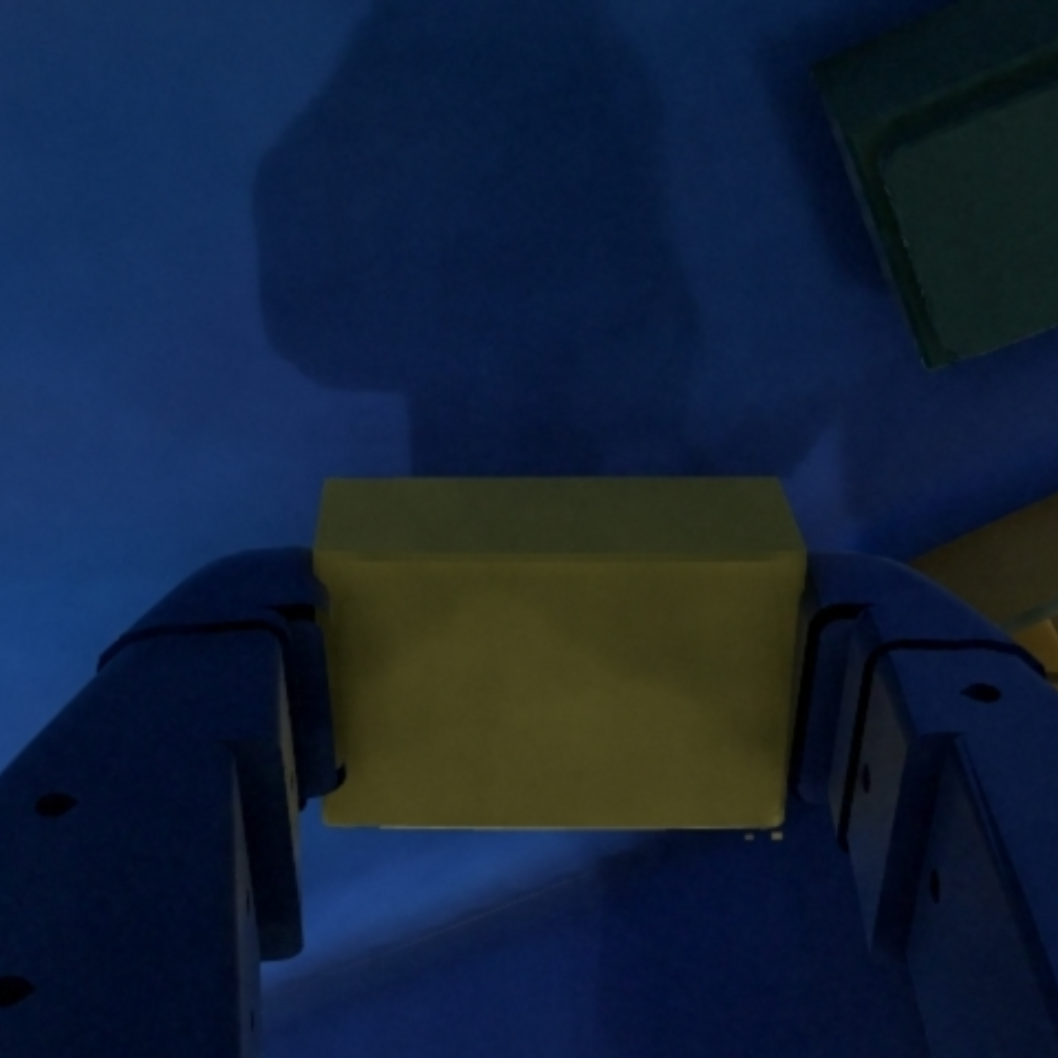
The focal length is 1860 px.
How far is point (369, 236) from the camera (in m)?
0.109
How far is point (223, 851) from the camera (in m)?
0.072
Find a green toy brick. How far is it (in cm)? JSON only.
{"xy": [979, 170], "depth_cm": 9.4}
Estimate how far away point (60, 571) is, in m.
0.122
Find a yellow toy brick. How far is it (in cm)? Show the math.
Position in the image: (569, 708)
Edges: (559, 476), (559, 828)
Size in pixels = 828 - 476 = 352 px
Actual size ≈ 1.8 cm
Distance from the camera = focal length * actual size / size in pixels = 1860 * 1.8 / 352 = 9.5 cm
